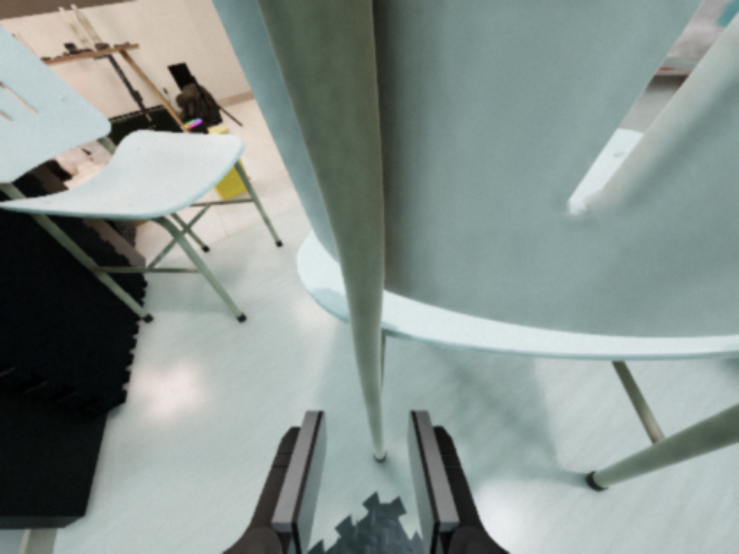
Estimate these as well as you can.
is the camera less than 100 centimeters away from the white chair at (139, 188)
yes
How far away from the viewer does point (614, 181) sit? Tell me briefly.
Point (614, 181) sits about 6.8 centimeters away.
What is the depth value of point (488, 260)? Tell me briefly.
It's 10.0 centimeters away.
Report the depth value at point (465, 427). Tell me briefly.
It's 52.3 centimeters away.
How far from the camera would you say point (374, 473) is? Tell me briefly.
The camera is 49.3 centimeters from point (374, 473).
How far back from the lens is point (329, 471)? Tell me briefly.
50.6 centimeters, roughly.
Which is further into the scene, point (194, 123) or point (231, 260)? Tell me briefly.
Point (194, 123), by depth.
Could you tell me how far apart point (329, 471) and the white chair at (139, 188) really are? Tell me briefly.
roughly 84.1 centimeters
